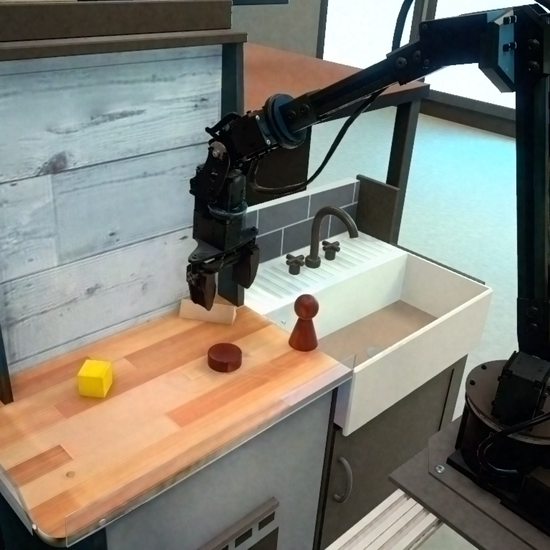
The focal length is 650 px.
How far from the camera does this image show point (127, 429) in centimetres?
68.2

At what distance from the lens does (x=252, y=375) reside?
0.777 m

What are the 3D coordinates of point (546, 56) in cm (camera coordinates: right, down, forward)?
(17.7, -14.2, 42.3)

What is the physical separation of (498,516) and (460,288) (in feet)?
1.882

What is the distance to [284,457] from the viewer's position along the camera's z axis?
79.9cm

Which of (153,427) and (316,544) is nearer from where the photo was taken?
(153,427)

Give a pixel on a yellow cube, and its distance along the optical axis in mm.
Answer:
[89, 379], 711 mm

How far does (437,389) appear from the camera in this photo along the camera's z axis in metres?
1.062

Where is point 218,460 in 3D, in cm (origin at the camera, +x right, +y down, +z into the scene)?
(-6.1, 20.0, 70.2)

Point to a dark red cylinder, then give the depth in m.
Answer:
(220, 359), 0.772 m

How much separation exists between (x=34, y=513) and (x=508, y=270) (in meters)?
2.030

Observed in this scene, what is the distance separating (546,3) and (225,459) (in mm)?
529

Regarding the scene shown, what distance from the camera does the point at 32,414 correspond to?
0.693 meters

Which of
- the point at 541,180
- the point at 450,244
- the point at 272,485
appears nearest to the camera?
the point at 541,180

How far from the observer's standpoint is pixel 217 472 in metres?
0.709

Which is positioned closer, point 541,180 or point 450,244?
point 541,180

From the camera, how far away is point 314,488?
2.906 feet

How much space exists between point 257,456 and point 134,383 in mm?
165

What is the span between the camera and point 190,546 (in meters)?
0.728
